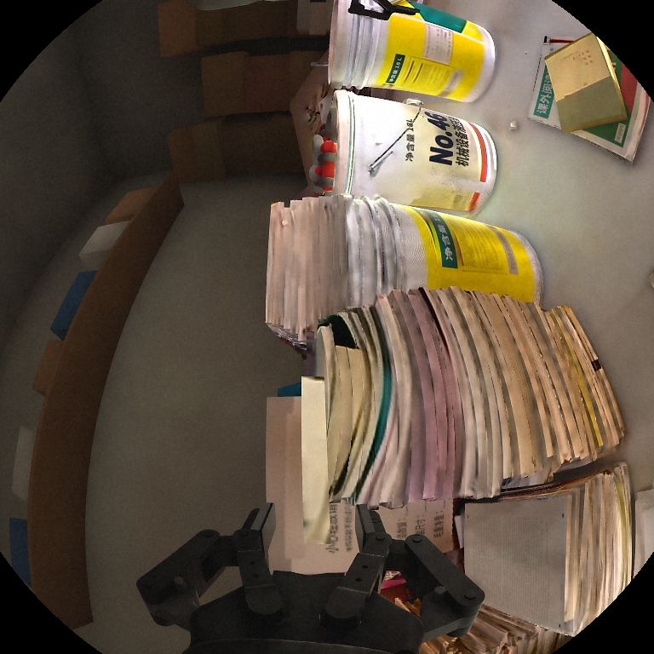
As far as I can tell, the spot at 380,310 is 267 millimeters from the camera.
In this image, the depth of the white bucket located at 458,157 is roughly 464 millimeters.
The distance from the white bucket located at 458,157 to the spot at 401,279 is 362 millimeters.
Of the two, the spot at 296,248 and the spot at 206,490, the one nearest the camera is the spot at 296,248.
The distance from the camera to the spot at 401,279 is 368 millimeters.
The distance between the lens and the spot at 397,225 is 377 millimeters.
A straight line from the spot at 381,71 to the spot at 296,248 would be 502 millimeters long.
In this image, the depth of the spot at 353,67 is roughly 410 millimeters.
